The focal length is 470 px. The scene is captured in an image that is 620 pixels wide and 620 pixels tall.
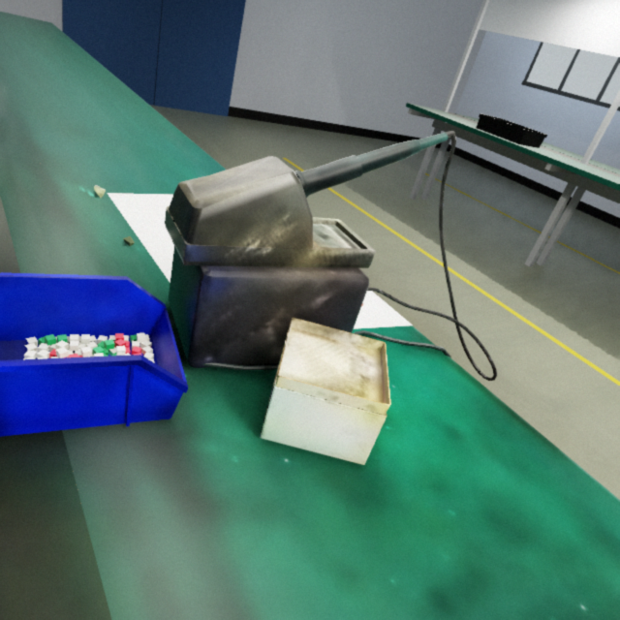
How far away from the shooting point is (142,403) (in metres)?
0.321

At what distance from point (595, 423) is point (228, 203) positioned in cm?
193.0

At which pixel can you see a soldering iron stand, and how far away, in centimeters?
[239, 216], 34.8 centimeters

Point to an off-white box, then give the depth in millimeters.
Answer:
[342,357], 366 millimeters

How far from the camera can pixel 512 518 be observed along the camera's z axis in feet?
1.120

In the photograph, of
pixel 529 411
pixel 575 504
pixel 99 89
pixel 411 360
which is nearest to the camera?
pixel 575 504

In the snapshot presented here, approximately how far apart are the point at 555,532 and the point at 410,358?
0.200 meters

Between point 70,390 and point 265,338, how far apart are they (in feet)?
0.514

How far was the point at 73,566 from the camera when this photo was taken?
0.240 metres

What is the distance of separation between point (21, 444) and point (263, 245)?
0.686 ft

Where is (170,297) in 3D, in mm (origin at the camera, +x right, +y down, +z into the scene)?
(-134, -12, 450)

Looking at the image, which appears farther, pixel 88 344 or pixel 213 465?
pixel 88 344

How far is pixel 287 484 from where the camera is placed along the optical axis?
12.46 inches

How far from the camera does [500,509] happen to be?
13.63 inches

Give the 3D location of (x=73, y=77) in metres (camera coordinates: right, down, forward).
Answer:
(-0.637, -0.626, 1.262)

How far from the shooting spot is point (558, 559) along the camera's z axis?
32.1 cm

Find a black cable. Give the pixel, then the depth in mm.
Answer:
(459,325), 523 mm

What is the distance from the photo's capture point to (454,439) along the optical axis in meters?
0.400

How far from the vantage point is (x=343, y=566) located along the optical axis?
0.277 m

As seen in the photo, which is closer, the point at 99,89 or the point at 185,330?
the point at 185,330

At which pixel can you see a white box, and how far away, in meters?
(345, 430), 0.332 meters
